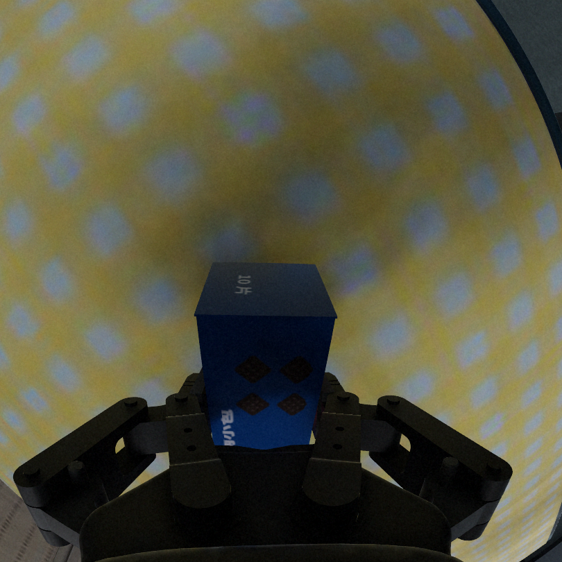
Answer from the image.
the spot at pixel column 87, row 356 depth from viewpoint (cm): 19.7
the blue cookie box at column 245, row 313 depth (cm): 9.8
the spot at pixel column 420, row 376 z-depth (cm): 21.8
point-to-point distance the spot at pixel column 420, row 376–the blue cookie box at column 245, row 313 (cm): 18.0
